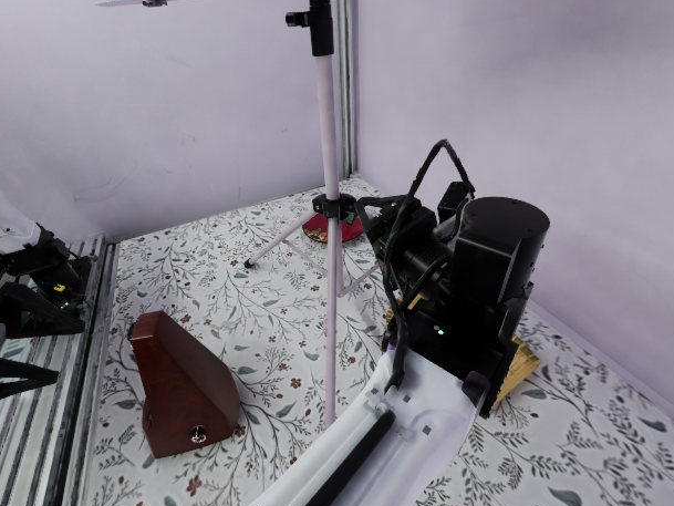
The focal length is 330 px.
Could you tell me how far apart pixel x=82, y=76 and pixel x=416, y=79 really are? Answer in a sentence.

The vector from pixel x=82, y=76 to pixel x=416, y=79 has a length of 0.713 m.

At what distance from the camera does pixel x=218, y=474 appear? Answer in a sentence.

Looking through the camera, pixel x=218, y=474 is about 0.420 m away.

Could you tell me how far apart pixel x=58, y=464 and pixel x=465, y=495 really are? Answer in a sentence.

The segment joining pixel x=58, y=464 and pixel x=465, y=495 has a length of 0.527 m.

distance from pixel x=308, y=117 to pixel x=218, y=474? Answer in a sentence.

The 3D distance between pixel x=308, y=117 and pixel x=218, y=474 comes to 0.822 m.

Is it pixel x=416, y=79 or pixel x=58, y=464 that's closer to the camera? Answer in a sentence.

In the depth comparison of pixel x=416, y=79 and pixel x=58, y=464, the closer one is pixel x=58, y=464.

How much extra depth does pixel x=308, y=117 have over pixel x=465, y=495? Answer in a sentence.

From the viewpoint, pixel x=308, y=117 is farther than pixel x=465, y=495 by approximately 0.510 m.

Pick the nearer of pixel x=666, y=196 and pixel x=82, y=76. Answer in a sentence.

Comparing pixel x=666, y=196 and pixel x=82, y=76, the smaller distance from the camera belongs to pixel x=666, y=196.

